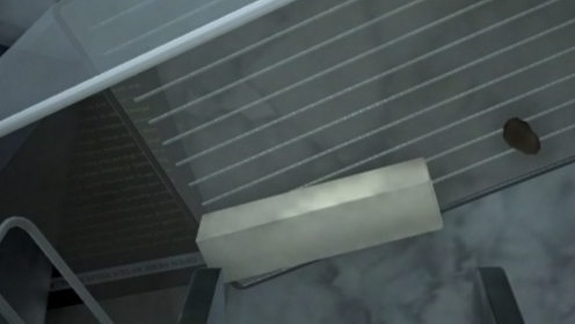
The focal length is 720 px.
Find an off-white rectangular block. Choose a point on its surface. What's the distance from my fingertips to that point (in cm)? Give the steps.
Where the fingertips would meet: pixel (350, 287), depth ≈ 18.4 cm
Off-white rectangular block: pixel (322, 218), depth ≈ 27.7 cm
Forward = object depth − fingertip depth = 27.7 − 18.4 = 9.3 cm
Right of the fingertips ≈ -0.8 cm
Down from the fingertips ≈ -0.1 cm
Straight-line distance = √(forward² + right² + down²) = √(9.3² + (-0.8)² + (-0.1)²) = 9.3 cm
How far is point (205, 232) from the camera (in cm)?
28.3
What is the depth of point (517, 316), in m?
0.154
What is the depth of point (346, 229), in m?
0.279
